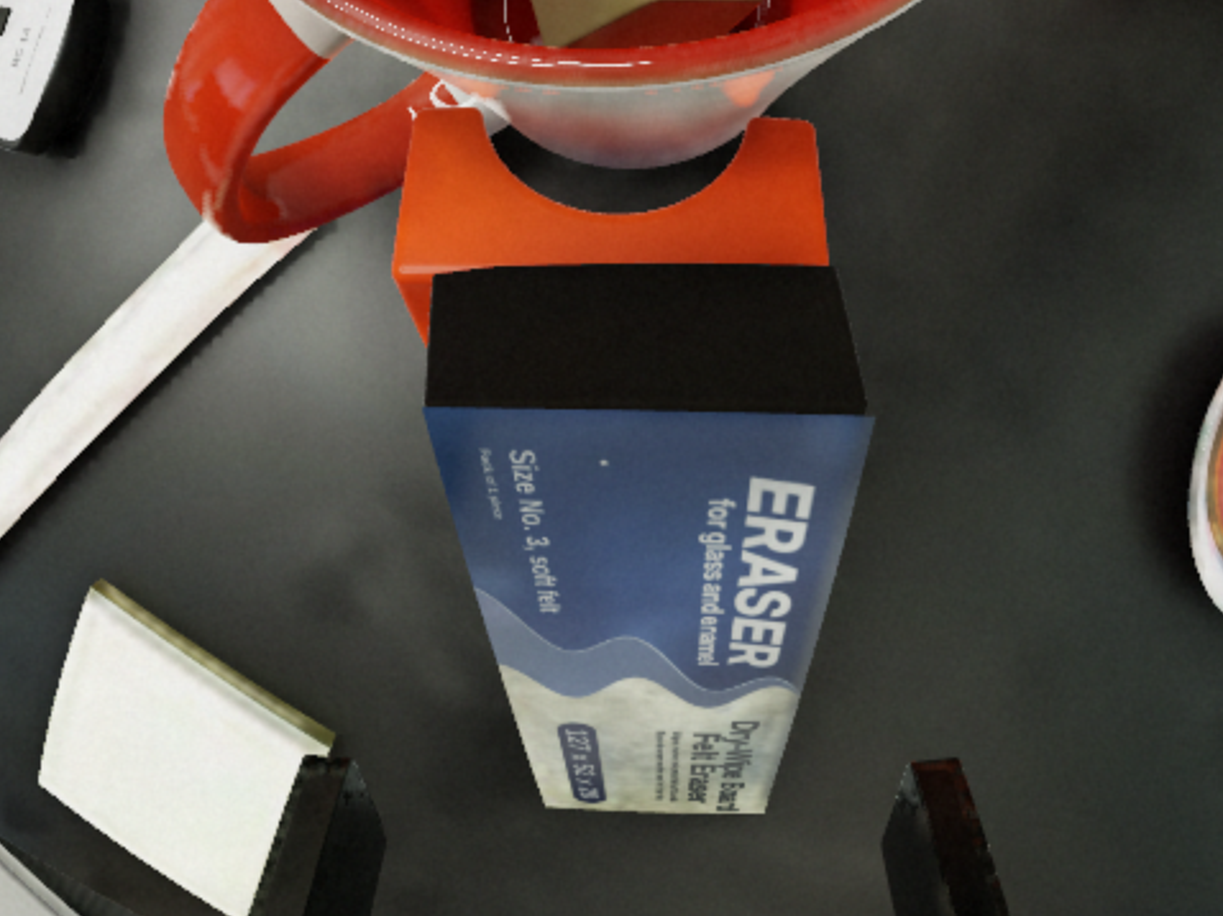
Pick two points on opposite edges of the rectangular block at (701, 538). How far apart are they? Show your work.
True size ≈ 4.9 cm
Edges: (458, 538), (843, 538)
Apparent size = 843 - 458 = 385 px
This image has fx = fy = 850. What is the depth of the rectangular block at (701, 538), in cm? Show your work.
Distance = focal length × true size / apparent size = 850 × 4.9 / 385 = 10.8 cm
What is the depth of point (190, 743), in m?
0.19
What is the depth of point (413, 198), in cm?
11.2
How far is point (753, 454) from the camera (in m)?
0.09
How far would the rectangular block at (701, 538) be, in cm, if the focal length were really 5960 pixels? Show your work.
Distance = focal length × true size / apparent size = 5960 × 4.9 / 385 = 75.9 cm
